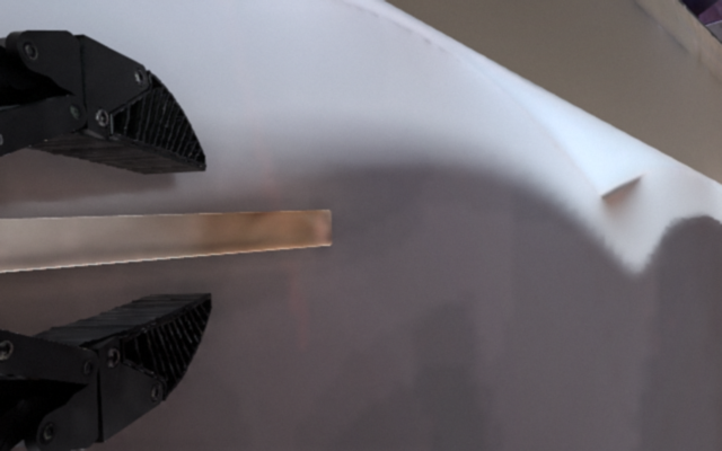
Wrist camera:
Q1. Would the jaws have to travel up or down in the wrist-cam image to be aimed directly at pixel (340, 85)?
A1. up

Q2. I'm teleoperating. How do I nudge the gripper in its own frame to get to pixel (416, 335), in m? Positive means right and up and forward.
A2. 0.098, -0.066, 0.112

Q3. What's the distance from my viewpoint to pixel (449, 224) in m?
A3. 0.312

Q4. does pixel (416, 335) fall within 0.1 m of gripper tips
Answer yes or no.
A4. no

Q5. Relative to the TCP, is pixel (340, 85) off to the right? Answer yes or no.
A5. yes

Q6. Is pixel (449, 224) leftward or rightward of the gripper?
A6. right

